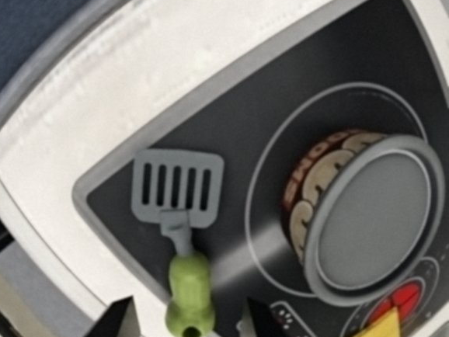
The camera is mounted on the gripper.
Can you confirm the jaws are lined up with point (63, 216) to within 5 centimeters?

nope

How far off is point (171, 102) from the hand's fingertips? [cm] Reply in plain English.

I'd put it at 8.7 centimeters.

Measure the gap from the fingertips to point (240, 185). [cm] Reply in plain English.

Distance is 5.9 centimeters.

If the hand keeps moving straight where it points, how far until the fingertips are level with point (63, 216)? [cm] Reply in plain English.

About 2.1 centimeters, forward only.

